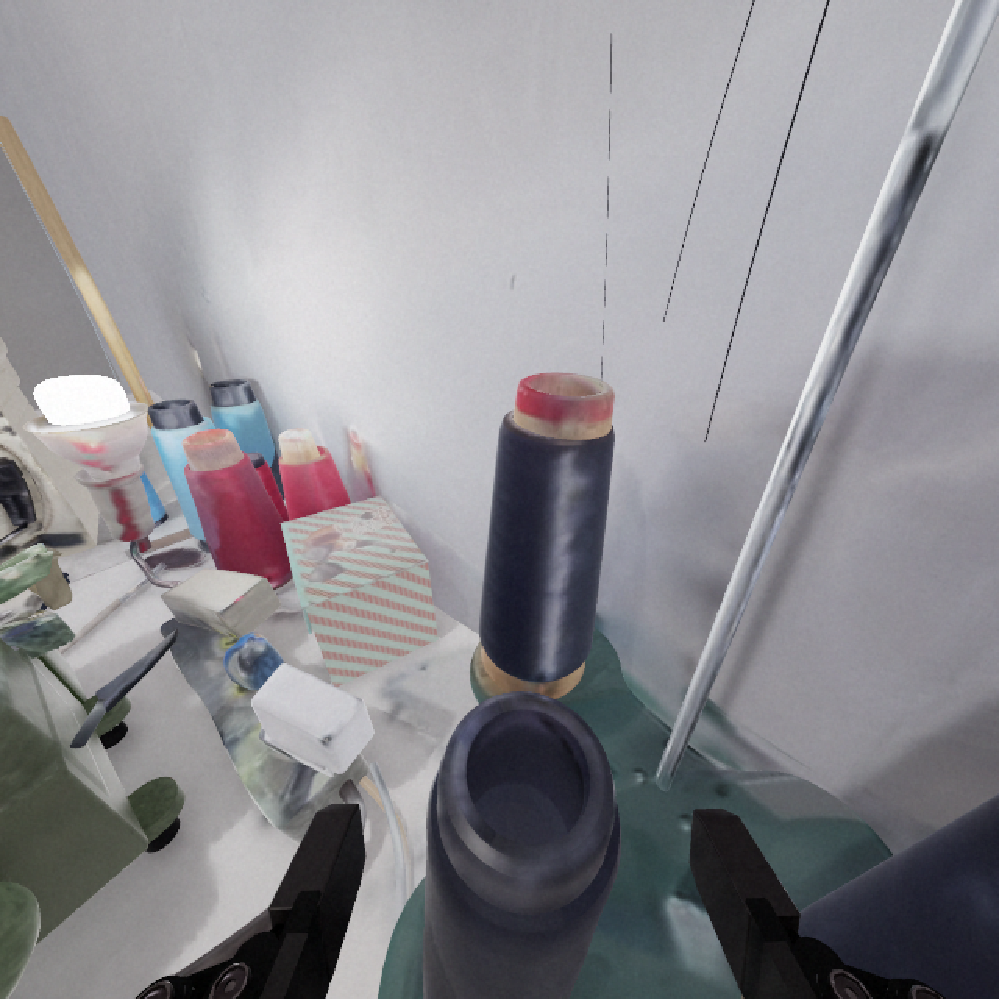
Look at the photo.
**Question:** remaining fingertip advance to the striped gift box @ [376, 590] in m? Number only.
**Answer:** 0.232

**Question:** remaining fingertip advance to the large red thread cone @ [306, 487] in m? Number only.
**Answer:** 0.316

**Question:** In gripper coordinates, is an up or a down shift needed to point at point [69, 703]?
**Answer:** down

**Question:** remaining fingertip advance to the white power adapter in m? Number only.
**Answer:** 0.134

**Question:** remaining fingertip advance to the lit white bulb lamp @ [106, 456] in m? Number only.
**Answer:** 0.232

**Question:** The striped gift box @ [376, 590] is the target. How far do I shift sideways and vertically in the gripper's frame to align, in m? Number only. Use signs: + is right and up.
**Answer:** -0.106, -0.049

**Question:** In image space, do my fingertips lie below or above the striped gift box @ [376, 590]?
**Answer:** below

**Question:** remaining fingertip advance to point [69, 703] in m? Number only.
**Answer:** 0.162

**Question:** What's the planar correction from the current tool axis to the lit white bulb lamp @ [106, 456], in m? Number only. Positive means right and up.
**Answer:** -0.306, 0.061

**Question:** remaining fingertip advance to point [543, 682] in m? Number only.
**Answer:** 0.124

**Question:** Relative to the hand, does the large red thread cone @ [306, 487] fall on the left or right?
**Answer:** left

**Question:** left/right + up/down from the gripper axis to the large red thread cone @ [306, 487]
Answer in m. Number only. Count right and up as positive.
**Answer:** -0.197, 0.022

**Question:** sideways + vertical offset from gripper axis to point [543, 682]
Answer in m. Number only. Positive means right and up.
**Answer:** 0.019, -0.054

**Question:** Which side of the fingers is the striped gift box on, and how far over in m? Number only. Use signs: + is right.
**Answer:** -0.106

